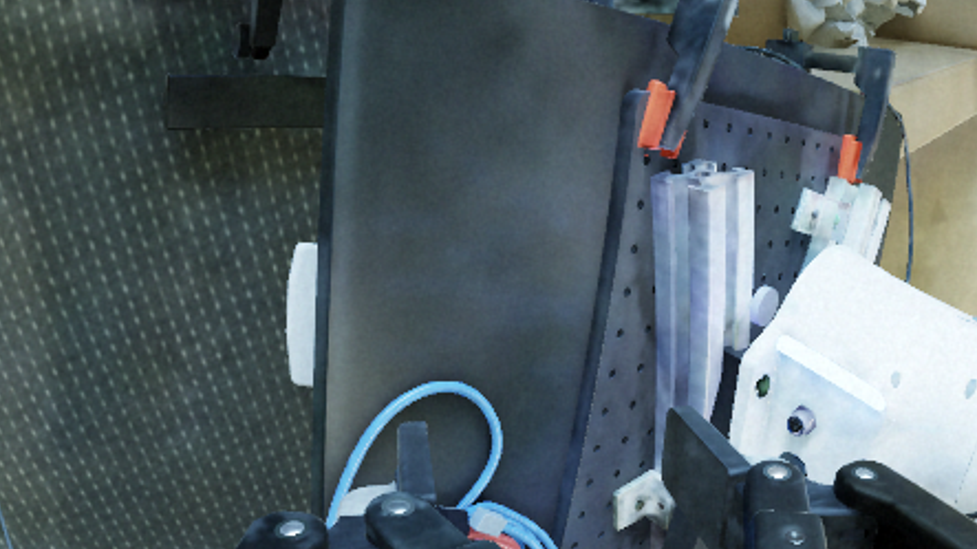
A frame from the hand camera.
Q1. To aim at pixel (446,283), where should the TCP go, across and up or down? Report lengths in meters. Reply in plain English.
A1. Translate 0.014 metres left and 0.005 metres up.

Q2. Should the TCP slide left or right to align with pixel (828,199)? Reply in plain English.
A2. Pixel (828,199)? right.

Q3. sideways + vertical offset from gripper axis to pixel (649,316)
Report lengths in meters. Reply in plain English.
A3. The gripper should go 0.114 metres right and 0.027 metres down.

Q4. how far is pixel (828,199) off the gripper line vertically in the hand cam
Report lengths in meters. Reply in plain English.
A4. Shift 0.044 metres up to line up.

